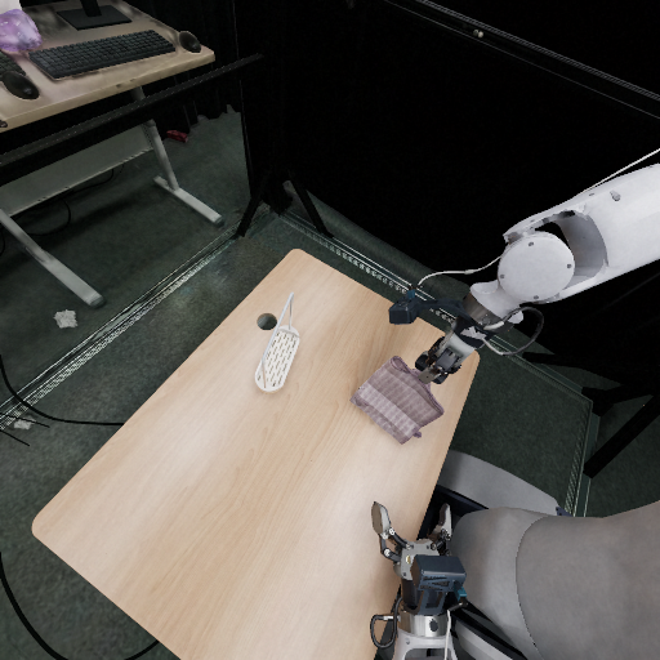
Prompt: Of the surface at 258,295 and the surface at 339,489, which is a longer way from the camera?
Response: surface at 258,295

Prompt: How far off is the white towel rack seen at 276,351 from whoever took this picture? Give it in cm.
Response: 69.0

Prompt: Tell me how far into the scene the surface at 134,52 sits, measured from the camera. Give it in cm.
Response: 98.8

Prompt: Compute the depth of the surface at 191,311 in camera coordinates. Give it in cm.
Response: 142.2

